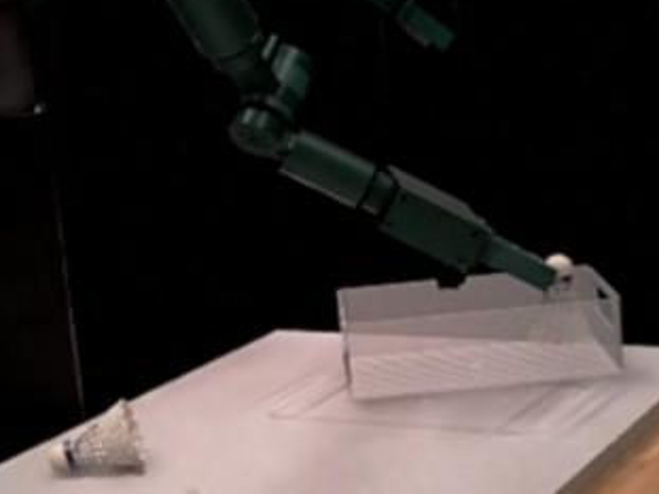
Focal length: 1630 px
<question>State how much farther from the camera the surface at (566, 251) is than the clear plastic bin near (537, 338).</question>
<answer>~115cm</answer>
<question>Give me the direct distance from the clear plastic bin near (537, 338) to the white shuttlecock near (123, 450).</question>
<answer>~40cm</answer>
<question>Of the two, the white shuttlecock near (123, 450) and the surface at (435, 124), which is closest to the camera?</question>
<answer>The white shuttlecock near (123, 450)</answer>
<question>Which of the surface at (215, 308) or the surface at (174, 389) is the shorter distance from the camera?</question>
<answer>The surface at (174, 389)</answer>
<question>Could you check which is nearer to the camera, the surface at (83, 289) or the surface at (490, 393)?</question>
<answer>The surface at (490, 393)</answer>
<question>Distance of the surface at (378, 28) from the lens?</question>
<answer>~282cm</answer>
